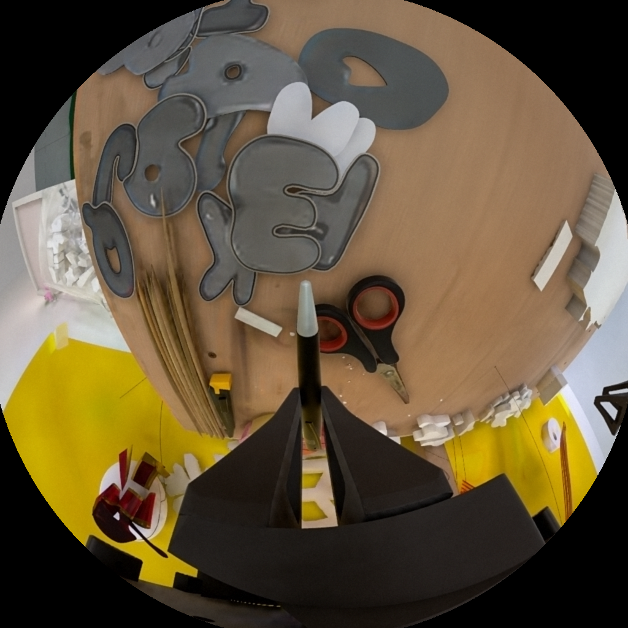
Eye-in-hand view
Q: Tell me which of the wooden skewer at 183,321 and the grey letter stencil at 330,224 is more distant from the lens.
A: the wooden skewer
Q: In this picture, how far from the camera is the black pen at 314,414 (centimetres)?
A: 11.0cm
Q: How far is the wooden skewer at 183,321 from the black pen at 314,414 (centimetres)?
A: 9.5cm
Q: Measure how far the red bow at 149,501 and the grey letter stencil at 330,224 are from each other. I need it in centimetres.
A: 30.5cm
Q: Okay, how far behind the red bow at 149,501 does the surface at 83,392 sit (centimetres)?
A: 13.8cm
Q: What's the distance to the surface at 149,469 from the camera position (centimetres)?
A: 16.6cm
